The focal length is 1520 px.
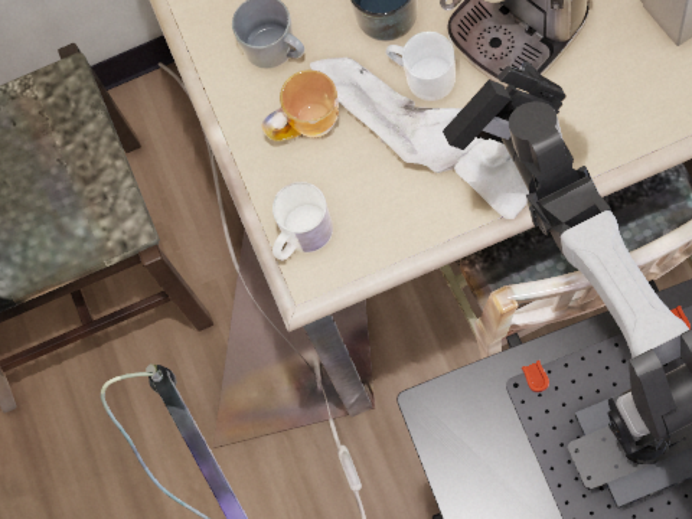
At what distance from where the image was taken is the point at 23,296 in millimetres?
2603

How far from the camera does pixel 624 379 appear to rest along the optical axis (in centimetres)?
212.0

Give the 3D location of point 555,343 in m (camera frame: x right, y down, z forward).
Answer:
(0.298, 0.120, 2.158)

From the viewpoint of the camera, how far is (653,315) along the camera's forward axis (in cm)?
167.6

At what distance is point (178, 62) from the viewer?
2.376m

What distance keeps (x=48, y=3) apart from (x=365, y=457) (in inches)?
41.75

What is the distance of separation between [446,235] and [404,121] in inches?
7.10

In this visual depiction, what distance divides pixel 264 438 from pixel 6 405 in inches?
20.45

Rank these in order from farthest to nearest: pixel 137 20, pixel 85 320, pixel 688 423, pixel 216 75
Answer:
1. pixel 137 20
2. pixel 85 320
3. pixel 216 75
4. pixel 688 423

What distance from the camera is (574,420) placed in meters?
2.111

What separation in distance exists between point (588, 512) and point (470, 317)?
0.752 metres

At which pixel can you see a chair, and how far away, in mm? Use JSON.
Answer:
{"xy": [45, 240], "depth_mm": 2626}

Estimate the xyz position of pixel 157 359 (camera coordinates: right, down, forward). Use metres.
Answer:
(-0.377, 0.201, 3.037)

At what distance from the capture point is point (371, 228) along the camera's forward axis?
224.9 cm

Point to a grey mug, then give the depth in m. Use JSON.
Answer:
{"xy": [265, 39], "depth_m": 2.360}

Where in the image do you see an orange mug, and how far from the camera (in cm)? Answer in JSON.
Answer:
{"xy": [306, 95], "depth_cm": 229.8}

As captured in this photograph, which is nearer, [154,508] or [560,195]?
[560,195]

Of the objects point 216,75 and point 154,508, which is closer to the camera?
point 216,75

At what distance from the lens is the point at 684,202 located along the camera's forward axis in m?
2.524

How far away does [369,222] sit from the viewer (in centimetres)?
225.2

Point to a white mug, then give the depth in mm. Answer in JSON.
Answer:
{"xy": [421, 74], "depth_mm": 2312}
